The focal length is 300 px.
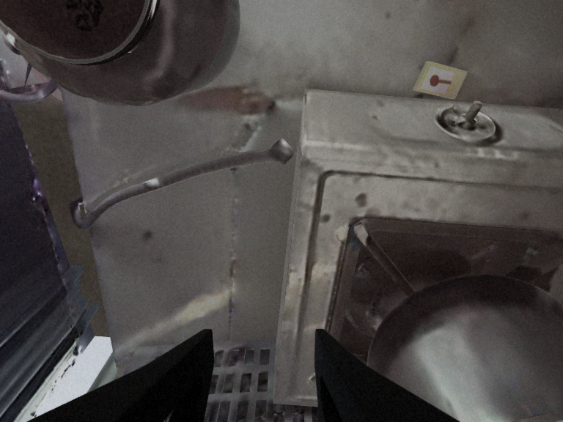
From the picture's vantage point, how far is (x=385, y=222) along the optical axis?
0.267m

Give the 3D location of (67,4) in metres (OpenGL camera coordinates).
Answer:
(-0.134, 0.130, -0.189)

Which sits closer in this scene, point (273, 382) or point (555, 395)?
point (555, 395)

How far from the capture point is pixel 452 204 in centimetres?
26.2

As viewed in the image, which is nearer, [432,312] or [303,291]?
[432,312]

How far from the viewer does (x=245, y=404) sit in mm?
579

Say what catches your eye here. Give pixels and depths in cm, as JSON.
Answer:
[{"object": "yellow matchbox", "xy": [439, 79], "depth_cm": 33.7}, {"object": "gas hose", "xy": [217, 164], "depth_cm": 27.9}]

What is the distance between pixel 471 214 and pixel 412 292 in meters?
0.087

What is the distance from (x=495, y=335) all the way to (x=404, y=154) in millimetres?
144

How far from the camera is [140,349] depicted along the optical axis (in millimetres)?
523

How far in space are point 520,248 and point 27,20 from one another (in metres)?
0.478

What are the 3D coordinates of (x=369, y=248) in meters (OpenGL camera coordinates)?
(0.072, -0.031, -0.249)

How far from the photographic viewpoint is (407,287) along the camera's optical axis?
0.866 ft

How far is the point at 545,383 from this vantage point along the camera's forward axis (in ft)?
0.565

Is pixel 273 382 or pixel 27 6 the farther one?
pixel 273 382

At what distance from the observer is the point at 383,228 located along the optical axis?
0.269 meters

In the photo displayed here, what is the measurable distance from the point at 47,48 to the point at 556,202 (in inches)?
15.71

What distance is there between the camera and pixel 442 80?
337 mm
